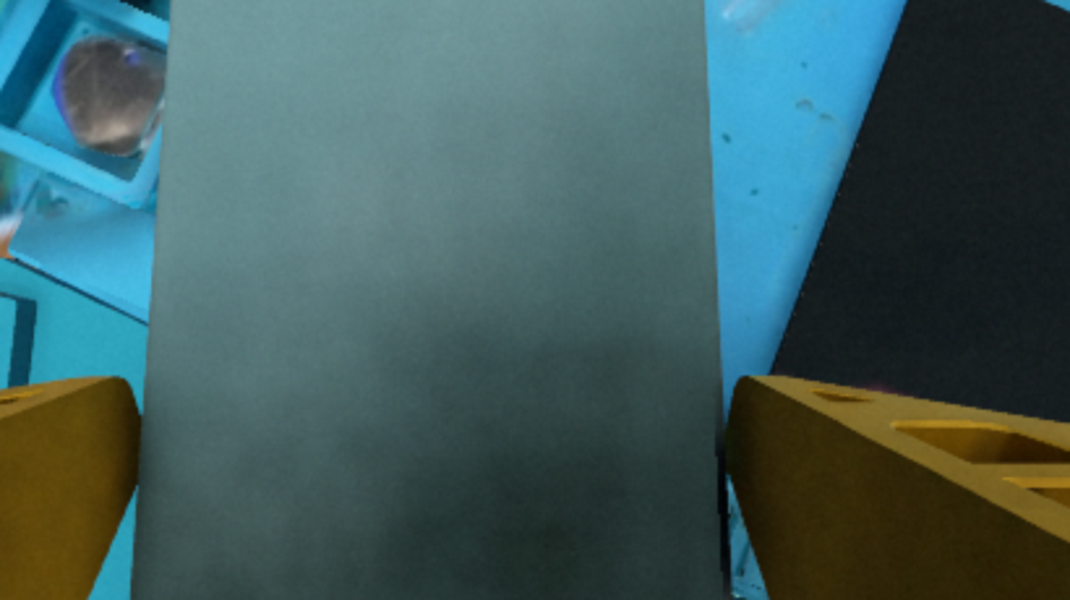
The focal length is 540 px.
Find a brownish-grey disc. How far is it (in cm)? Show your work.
Position in the image: (110, 110)
Edges: (102, 153), (116, 42)
Apparent size = √((116 − 102)² + (153 − 42)²) = 112 px
True size ≈ 2.9 cm
Distance = focal length × true size / apparent size = 540 × 2.9 / 112 = 14.0 cm
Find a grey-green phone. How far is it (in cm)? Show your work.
Position in the image: (497, 199)
Edges: (148, 315), (720, 315)
Apparent size = 720 − 148 = 572 px
True size ≈ 7.6 cm
Distance = focal length × true size / apparent size = 540 × 7.6 / 572 = 7.2 cm
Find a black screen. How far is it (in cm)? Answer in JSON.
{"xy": [982, 113], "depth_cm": 14.3}
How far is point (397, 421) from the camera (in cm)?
7.1
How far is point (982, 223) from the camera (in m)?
0.140
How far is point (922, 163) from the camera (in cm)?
14.1
